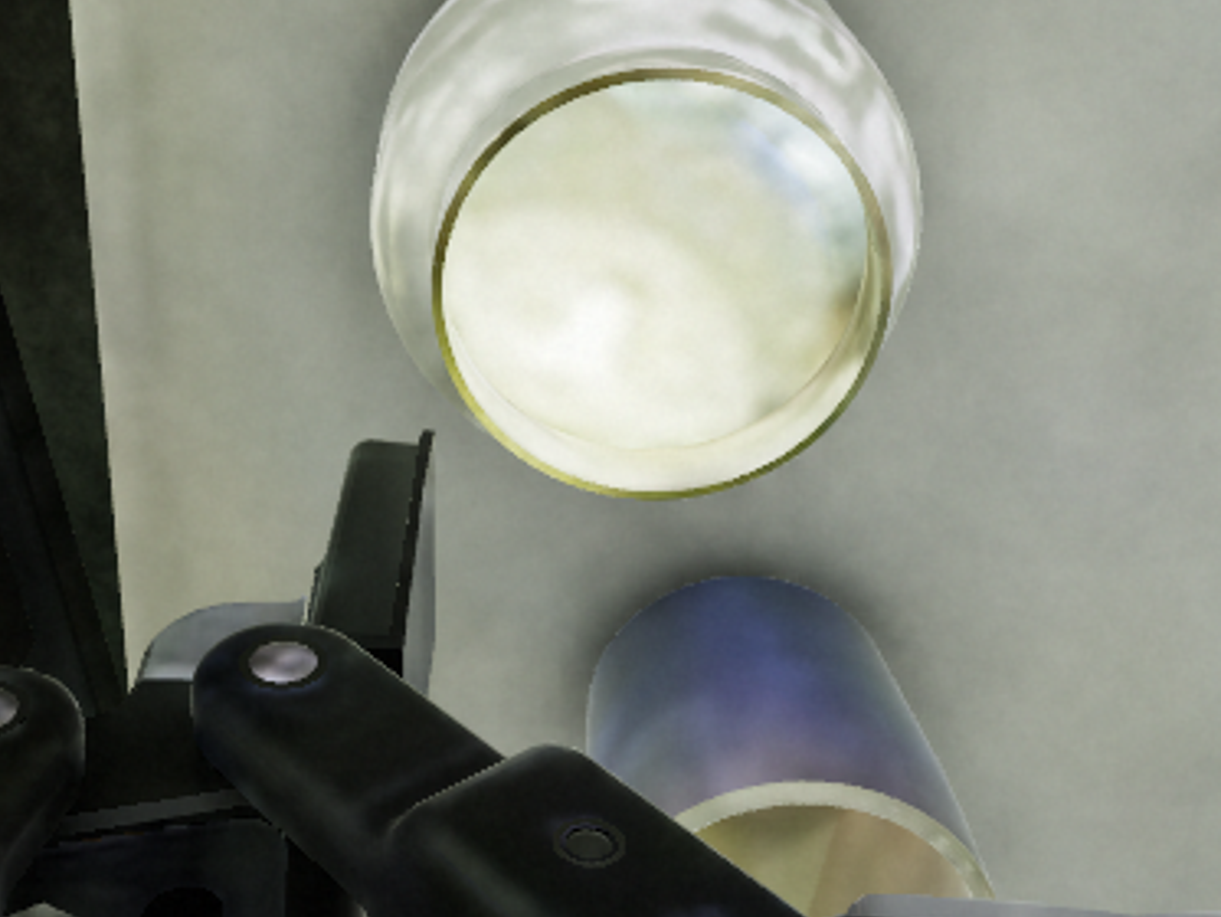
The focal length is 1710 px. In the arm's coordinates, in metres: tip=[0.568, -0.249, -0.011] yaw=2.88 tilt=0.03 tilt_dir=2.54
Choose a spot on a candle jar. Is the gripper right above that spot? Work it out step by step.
Candle jar: at (548, 260)
Going straight down, the gripper lands at: (768, 247)
Offset right in the picture ≈ -0.029 m
Offset up in the picture ≈ -0.003 m
Picture right, in the arm's axes = (cos(yaw), sin(yaw)) = (cos(2.88), sin(2.88)) = (-0.966, 0.259)
Picture up, in the arm's axes = (-sin(yaw), cos(yaw)) = (-0.259, -0.966)
Move = offset right * picture right + offset up * picture up = -0.029 * (-0.966, 0.259) + (-0.003) * (-0.259, -0.966) = (0.029, -0.005) m
Goal = tip + move = (0.568, -0.249) + (0.029, -0.005) = (0.597, -0.254) m
Length of the move = sqrt(0.029^2 + (-0.005)^2) = 0.029 m
Lined up (within 0.02 m)? 0.029 >= 0.02, so no
